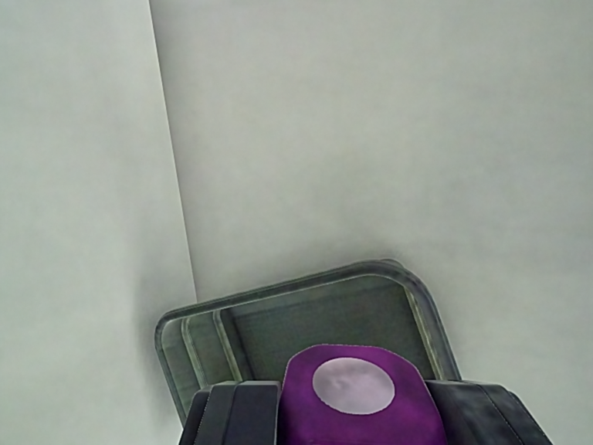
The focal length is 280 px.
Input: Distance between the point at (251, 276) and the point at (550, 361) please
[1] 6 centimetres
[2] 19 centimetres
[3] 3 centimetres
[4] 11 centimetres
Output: 2
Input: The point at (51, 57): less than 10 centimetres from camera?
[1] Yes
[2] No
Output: 2
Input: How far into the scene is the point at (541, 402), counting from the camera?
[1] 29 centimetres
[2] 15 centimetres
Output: 2
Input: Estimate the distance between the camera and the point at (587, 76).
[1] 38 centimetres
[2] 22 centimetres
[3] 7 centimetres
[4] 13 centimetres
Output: 4
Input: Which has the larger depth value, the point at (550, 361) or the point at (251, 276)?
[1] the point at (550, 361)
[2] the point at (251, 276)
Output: 2
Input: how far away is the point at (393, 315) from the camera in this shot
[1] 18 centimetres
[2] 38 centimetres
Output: 1
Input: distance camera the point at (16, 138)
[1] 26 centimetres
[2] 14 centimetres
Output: 2
